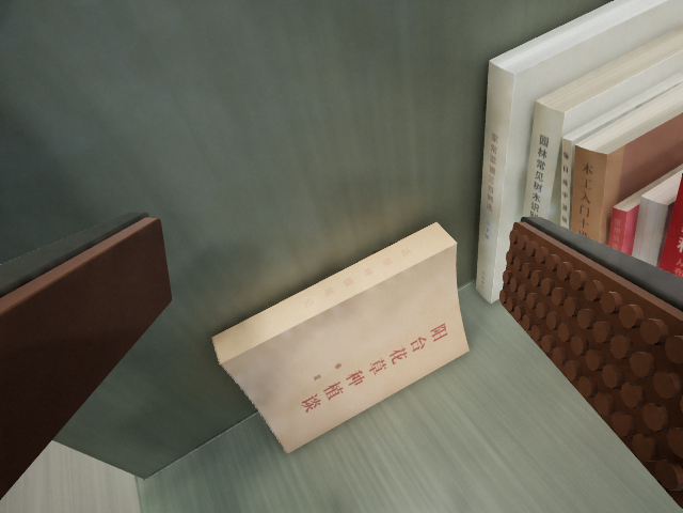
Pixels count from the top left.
(1) Which of the spot at (314, 91) and the beige book at (294, 377) is at the greater distance from the camera? Tell me briefly.
Solution: Farther: the beige book at (294, 377)
(2) please estimate depth for the spot at (661, 81)
Tell me briefly.
Solution: 11.6 inches from the camera.
(3) The spot at (168, 139) vs the spot at (223, 241): is the first one farther from the camera?
Solution: No
(4) distance the beige book at (294, 377) and the spot at (622, 189)
Tell me briefly.
Solution: Somewhere around 11.2 inches.
(5) Quick check: how far is the spot at (223, 241) from the spot at (314, 91)? Tell me briefly.
Solution: Straight line: 4.3 inches.
(6) Tell me the distance from the camera to the spot at (231, 407). Tell me briefly.
Solution: 15.1 inches from the camera.
(7) Let me know the depth of the spot at (648, 65). Tell me briefly.
Solution: Estimated at 11.0 inches.
(8) What's the z-distance of the spot at (622, 189) from the camera? Tell me briefly.
Solution: Estimated at 10.4 inches.
